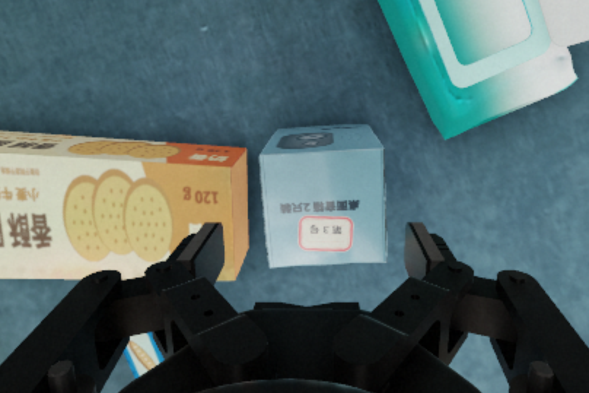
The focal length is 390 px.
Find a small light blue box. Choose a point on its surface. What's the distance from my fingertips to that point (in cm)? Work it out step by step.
Where the fingertips would meet: pixel (314, 237), depth ≈ 18.1 cm
Small light blue box: pixel (340, 178), depth ≈ 21.8 cm
Ahead = object depth - fingertip depth = 21.8 - 18.1 = 3.7 cm
Right of the fingertips ≈ 1.3 cm
Down from the fingertips ≈ -2.5 cm
Straight-line distance = √(ahead² + right² + down²) = √(3.7² + 1.3² + (-2.5)²) = 4.7 cm
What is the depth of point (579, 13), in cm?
23.0
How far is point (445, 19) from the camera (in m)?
0.25
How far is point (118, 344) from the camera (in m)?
0.12
